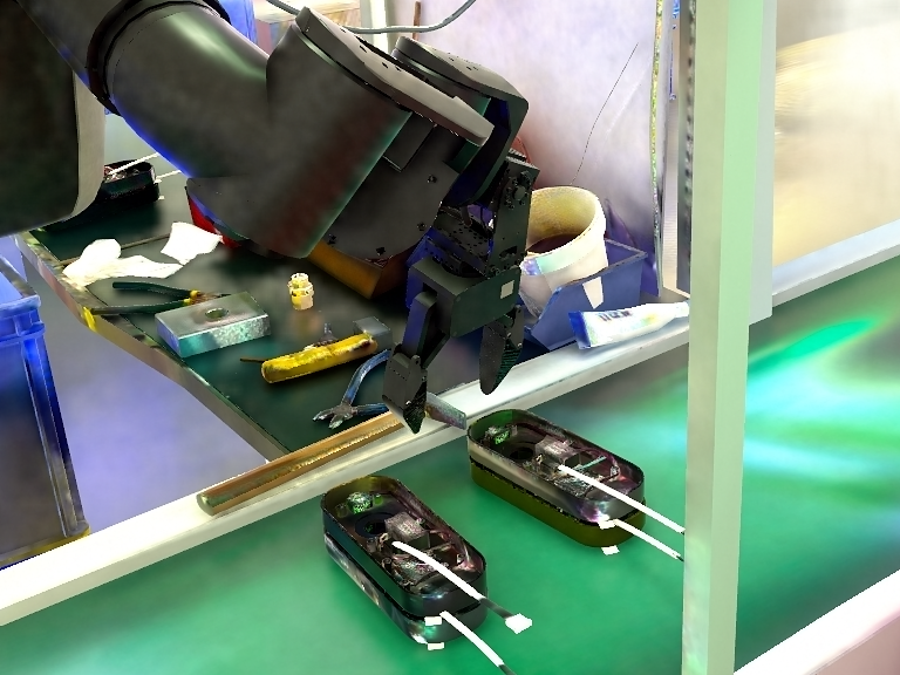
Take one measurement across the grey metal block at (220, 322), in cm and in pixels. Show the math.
Real size ≈ 11.3 cm
Opposite edges: (162, 337), (264, 311)
Size in pixels = √((264 - 162)² + (337 - 311)²) = 105 px
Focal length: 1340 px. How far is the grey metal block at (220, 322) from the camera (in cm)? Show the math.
Distance = focal length × real size / size in pixels = 1340 × 11.3 / 105 = 144.2 cm
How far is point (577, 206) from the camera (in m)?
1.497
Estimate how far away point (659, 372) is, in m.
1.405
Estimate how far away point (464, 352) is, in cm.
145.3
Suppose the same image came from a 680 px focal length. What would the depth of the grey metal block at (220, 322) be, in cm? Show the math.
Distance = focal length × real size / size in pixels = 680 × 11.3 / 105 = 73.2 cm
